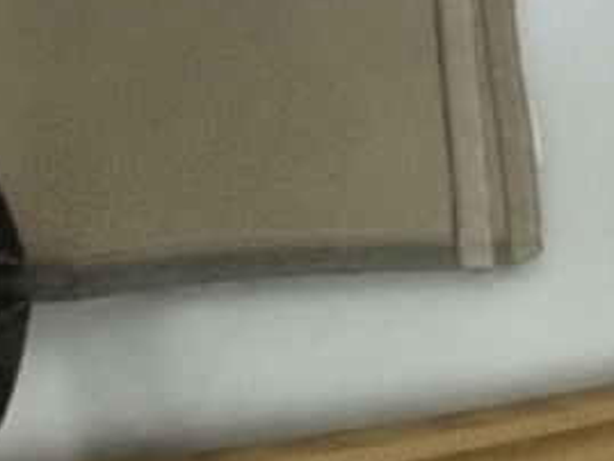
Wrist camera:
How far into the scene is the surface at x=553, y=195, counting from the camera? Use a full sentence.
The distance from the camera to the surface at x=553, y=195 is 27.1 cm.

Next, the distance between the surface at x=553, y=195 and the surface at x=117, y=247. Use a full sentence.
The distance separating the surface at x=553, y=195 and the surface at x=117, y=247 is roughly 18.1 cm.

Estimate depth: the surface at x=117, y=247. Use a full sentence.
The range from the camera to the surface at x=117, y=247 is 21.0 cm.

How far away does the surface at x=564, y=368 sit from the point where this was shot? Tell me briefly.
The depth of the surface at x=564, y=368 is 27.0 cm.

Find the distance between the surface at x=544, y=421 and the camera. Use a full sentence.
Measured from the camera, the surface at x=544, y=421 is 23.8 cm away.

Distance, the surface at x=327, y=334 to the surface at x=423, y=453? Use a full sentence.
A straight line from the surface at x=327, y=334 to the surface at x=423, y=453 would be 5.7 cm long.

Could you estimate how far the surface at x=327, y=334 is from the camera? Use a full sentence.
Relative to the camera, the surface at x=327, y=334 sits at a depth of 24.4 cm.

